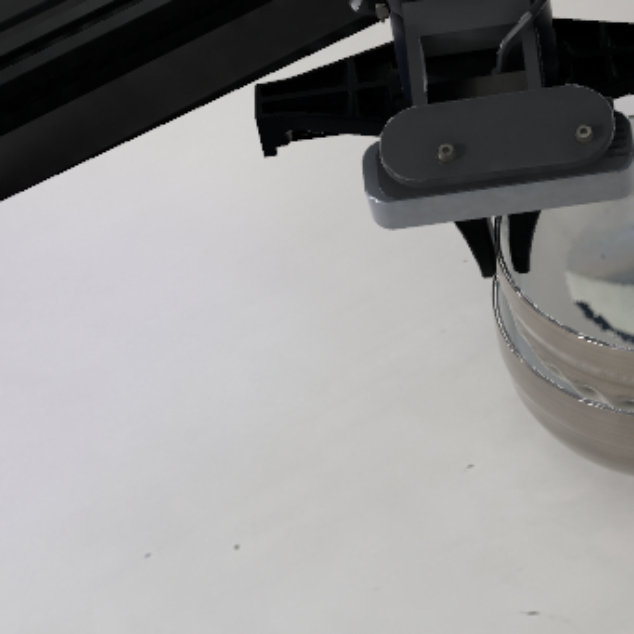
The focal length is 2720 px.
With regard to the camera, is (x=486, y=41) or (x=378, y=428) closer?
(x=486, y=41)

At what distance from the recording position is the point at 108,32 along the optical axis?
1350 mm

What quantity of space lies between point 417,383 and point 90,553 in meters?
0.16

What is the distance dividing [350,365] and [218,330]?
2.43 inches

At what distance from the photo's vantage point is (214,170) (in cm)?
123.6

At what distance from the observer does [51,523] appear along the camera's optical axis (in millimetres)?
1083

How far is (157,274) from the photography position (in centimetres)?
118.7

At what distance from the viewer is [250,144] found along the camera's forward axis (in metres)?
1.25

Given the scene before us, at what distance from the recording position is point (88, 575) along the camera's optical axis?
106.1cm

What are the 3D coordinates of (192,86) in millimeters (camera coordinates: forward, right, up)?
(1653, -76, 140)

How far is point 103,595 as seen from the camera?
1.05m

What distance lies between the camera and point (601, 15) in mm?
1299

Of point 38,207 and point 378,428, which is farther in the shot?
point 38,207

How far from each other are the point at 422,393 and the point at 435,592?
10.9cm

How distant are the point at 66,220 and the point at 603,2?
0.939 ft

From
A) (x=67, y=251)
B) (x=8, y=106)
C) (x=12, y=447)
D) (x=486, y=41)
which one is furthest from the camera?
(x=8, y=106)

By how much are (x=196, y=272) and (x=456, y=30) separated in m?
0.30

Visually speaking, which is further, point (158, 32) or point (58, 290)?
point (158, 32)

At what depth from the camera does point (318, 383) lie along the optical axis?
3.707 ft

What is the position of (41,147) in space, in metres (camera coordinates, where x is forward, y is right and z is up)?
(1.624, -0.164, 0.101)

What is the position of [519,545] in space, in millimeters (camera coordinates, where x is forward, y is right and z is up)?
(1056, 79, -89)

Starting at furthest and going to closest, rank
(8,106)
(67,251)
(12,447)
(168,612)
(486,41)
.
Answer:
(8,106) → (67,251) → (12,447) → (168,612) → (486,41)

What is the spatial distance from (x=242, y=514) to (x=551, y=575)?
0.13 m
